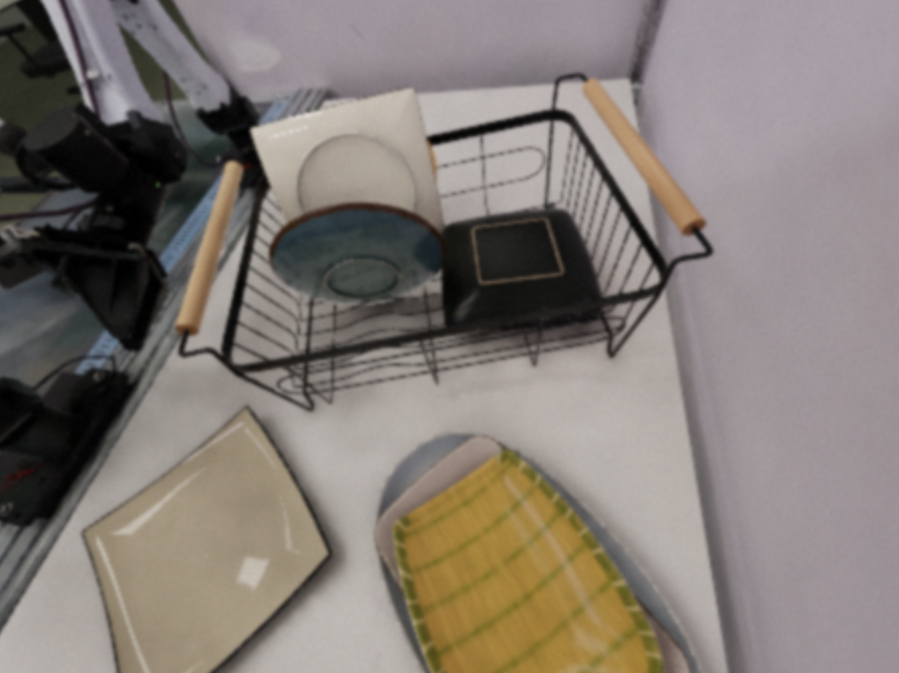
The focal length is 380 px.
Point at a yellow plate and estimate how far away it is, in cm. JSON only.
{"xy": [523, 645], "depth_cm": 31.5}
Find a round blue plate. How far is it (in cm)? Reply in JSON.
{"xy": [306, 248], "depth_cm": 41.0}
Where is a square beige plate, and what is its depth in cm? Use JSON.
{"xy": [163, 595], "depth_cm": 39.6}
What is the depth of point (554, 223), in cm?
51.4
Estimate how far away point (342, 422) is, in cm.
47.9
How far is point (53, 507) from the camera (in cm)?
47.7
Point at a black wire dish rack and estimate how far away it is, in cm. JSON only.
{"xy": [676, 205], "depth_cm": 32.4}
